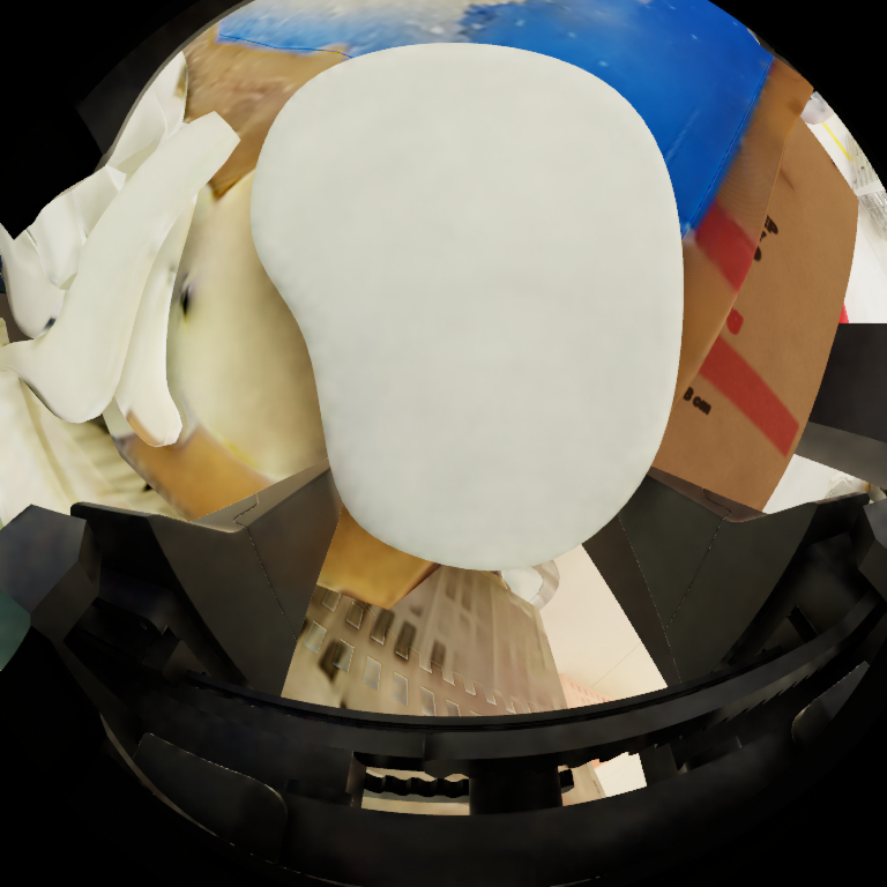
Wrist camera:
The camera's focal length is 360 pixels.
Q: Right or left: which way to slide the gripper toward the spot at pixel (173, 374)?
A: Relative to my fingers, the spot at pixel (173, 374) is on my left.
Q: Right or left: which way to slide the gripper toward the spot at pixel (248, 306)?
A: Relative to my fingers, the spot at pixel (248, 306) is on my left.
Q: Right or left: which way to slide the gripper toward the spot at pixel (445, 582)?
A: Relative to my fingers, the spot at pixel (445, 582) is on my left.
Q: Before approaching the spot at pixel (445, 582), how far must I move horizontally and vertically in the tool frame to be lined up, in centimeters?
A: The alignment correction needed for the spot at pixel (445, 582) in the gripper's own frame is 1.4 cm left and 19.8 cm down.
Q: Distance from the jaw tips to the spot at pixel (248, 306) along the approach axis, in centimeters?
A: Along the gripper's pointing direction, the spot at pixel (248, 306) lies ahead of the fingertips by 1.7 cm.
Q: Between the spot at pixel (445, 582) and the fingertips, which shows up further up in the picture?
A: The fingertips are further up in the picture.
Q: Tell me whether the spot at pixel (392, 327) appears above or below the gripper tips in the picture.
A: The spot at pixel (392, 327) appears above the gripper tips in the picture.
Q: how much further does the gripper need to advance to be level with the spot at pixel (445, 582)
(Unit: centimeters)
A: The remaining forward travel before the fingers are even with the spot at pixel (445, 582) is 13.8 cm.
